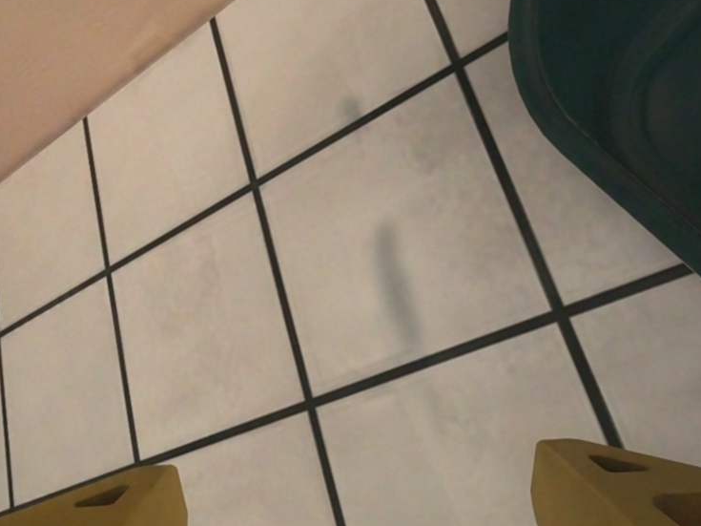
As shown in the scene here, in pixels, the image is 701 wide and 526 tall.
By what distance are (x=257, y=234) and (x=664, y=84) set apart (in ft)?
0.525

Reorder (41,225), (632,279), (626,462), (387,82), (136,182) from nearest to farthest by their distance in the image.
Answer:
(626,462), (632,279), (387,82), (136,182), (41,225)

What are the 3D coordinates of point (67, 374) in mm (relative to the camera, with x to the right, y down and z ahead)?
(-150, 59, 301)

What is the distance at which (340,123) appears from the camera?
243 mm

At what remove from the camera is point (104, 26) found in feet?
0.926

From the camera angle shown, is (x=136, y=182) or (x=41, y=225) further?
(x=41, y=225)

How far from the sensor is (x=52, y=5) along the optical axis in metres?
0.263

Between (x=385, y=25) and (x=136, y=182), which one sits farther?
(x=136, y=182)

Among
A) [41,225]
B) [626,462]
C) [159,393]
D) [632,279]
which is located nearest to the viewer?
[626,462]

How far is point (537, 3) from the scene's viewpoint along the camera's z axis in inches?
5.55

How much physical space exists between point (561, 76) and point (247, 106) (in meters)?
0.156

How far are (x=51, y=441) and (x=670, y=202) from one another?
302 mm

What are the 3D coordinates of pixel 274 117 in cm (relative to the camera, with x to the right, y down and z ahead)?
(-3.4, -6.5, 26.1)

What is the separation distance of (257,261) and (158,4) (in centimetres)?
13.7

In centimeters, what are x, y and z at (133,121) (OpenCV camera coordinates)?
(-11.7, -7.5, 30.9)

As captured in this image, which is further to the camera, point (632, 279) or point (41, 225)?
point (41, 225)

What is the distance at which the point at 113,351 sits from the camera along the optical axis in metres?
0.287

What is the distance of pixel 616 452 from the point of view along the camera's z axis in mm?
81

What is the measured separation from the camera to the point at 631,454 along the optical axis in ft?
0.261

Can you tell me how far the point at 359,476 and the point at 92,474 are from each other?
0.487 feet

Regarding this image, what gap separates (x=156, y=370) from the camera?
0.885 ft

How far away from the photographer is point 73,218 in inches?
12.60
